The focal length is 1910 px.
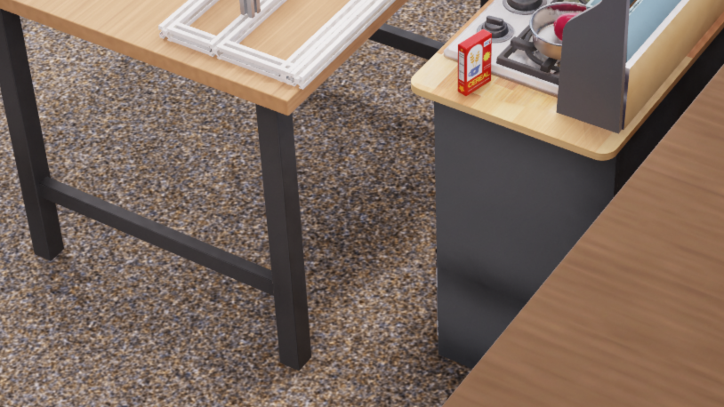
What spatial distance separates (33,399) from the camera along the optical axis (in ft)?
9.19

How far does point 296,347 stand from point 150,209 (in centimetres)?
45.3

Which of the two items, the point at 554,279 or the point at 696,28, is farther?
the point at 696,28

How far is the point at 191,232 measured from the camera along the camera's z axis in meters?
3.07

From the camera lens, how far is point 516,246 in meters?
2.60

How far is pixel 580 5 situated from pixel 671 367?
738mm

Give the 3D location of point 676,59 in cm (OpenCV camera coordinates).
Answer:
(40.3, -18.4, 246.2)

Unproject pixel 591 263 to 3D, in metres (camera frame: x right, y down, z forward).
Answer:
(0.238, 0.062, 1.987)

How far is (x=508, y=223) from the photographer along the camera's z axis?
2.58 meters

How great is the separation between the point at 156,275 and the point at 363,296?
1.080 feet

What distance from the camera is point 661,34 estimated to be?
2.37 m

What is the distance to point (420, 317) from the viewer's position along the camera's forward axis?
9.512 ft

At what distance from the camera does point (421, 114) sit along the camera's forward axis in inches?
128.83

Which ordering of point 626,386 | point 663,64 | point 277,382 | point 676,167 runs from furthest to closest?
point 277,382, point 663,64, point 676,167, point 626,386

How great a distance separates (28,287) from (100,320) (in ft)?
0.48

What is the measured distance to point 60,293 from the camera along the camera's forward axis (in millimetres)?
2969

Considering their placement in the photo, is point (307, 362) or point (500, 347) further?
point (307, 362)
